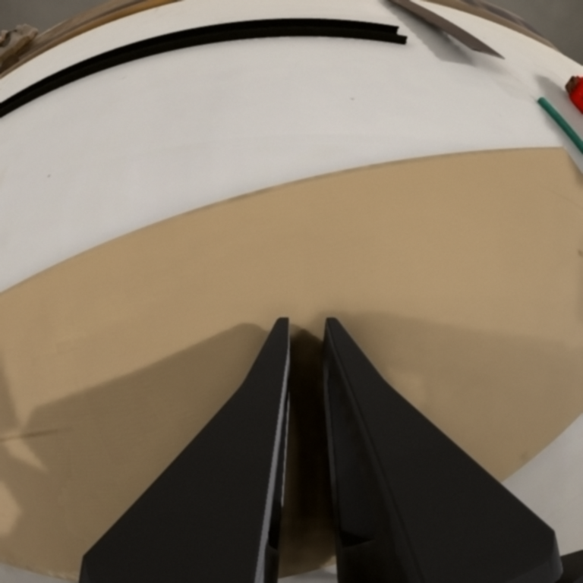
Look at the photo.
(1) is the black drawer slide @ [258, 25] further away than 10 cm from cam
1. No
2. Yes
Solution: 2
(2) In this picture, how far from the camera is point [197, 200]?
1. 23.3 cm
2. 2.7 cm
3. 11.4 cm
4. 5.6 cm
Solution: 3
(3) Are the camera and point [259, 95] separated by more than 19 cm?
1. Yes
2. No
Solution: 2
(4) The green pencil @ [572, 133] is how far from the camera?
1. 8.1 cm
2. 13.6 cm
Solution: 2
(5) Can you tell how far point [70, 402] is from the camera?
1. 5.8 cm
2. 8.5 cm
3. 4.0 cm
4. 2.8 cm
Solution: 2
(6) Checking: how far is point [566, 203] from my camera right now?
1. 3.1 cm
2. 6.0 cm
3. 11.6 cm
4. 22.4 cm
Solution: 3
